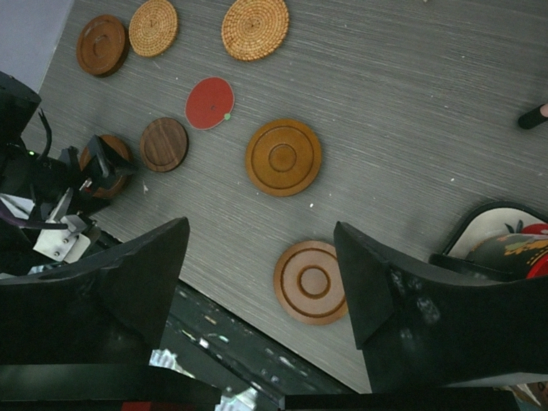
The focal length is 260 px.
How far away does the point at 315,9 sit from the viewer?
0.377 meters

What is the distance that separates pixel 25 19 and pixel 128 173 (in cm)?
43.8

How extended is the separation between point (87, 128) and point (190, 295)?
1.178 feet

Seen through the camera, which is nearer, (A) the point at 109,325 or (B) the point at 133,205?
(A) the point at 109,325

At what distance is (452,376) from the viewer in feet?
0.198

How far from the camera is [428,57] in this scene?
13.15 inches

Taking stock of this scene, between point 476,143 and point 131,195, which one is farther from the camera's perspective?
point 131,195

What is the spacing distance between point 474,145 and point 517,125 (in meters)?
0.048

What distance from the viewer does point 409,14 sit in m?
0.343

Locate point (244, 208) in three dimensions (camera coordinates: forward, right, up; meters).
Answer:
(0.389, -0.044, -0.005)

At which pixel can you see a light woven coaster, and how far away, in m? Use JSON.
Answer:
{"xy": [255, 36], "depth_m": 0.392}

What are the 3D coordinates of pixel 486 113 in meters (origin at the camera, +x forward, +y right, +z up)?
(0.313, 0.254, 0.109)

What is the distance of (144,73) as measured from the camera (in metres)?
0.452

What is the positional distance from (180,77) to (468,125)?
0.421m

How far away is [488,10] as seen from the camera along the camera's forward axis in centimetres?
31.9

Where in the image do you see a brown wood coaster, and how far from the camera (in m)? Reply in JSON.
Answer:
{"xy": [280, 143], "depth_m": 0.371}

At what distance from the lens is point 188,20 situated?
0.434 m

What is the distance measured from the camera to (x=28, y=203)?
0.507m

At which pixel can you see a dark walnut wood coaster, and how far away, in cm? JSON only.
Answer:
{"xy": [155, 145], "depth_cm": 42.8}

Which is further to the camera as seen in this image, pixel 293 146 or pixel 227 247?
pixel 227 247
